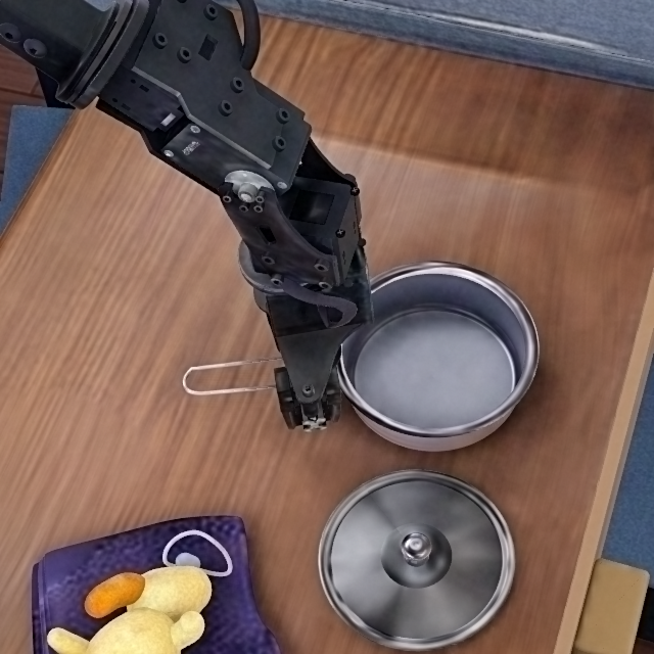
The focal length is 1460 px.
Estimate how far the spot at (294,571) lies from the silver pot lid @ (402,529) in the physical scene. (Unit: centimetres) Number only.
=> 5.4
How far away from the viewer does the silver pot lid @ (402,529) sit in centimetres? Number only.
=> 68.5
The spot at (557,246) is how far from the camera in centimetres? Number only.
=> 77.5
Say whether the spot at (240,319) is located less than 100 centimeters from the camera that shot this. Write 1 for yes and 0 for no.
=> 1
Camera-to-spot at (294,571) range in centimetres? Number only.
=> 68.1
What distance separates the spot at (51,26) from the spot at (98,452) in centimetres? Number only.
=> 25.8
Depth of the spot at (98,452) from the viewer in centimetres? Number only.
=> 72.2
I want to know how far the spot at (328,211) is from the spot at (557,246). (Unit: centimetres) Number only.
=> 21.8
